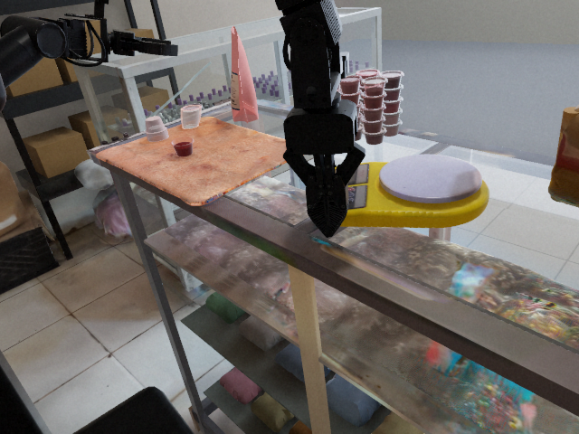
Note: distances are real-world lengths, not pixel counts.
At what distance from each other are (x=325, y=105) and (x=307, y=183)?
4.72 inches

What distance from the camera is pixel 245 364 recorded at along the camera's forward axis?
1100 millimetres

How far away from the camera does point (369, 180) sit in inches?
26.73

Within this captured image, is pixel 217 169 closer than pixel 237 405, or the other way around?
pixel 217 169

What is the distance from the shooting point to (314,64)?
1.475 feet

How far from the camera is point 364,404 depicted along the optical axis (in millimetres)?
908

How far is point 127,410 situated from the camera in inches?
53.14

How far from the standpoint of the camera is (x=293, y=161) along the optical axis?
55.7cm

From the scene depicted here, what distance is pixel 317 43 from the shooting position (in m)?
0.439

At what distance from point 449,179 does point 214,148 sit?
0.485 meters

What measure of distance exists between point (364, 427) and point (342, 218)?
1.810 ft

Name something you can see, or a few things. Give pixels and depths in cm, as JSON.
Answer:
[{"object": "pink pouch", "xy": [248, 104], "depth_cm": 103.3}, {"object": "lidded cup", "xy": [378, 87], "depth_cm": 79.7}, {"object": "orange mat", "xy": [236, 163], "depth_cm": 84.2}, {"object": "yellow kitchen scale", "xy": [402, 184], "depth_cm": 62.5}]

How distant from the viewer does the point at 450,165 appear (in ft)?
2.177

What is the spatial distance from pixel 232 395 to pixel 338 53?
1.142m

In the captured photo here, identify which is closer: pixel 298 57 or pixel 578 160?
pixel 298 57

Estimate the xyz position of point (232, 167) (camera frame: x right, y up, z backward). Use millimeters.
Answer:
(-102, 90, -826)

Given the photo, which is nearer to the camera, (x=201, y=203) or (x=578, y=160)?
(x=578, y=160)

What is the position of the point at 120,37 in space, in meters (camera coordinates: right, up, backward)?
(-0.403, 0.429, -1.098)
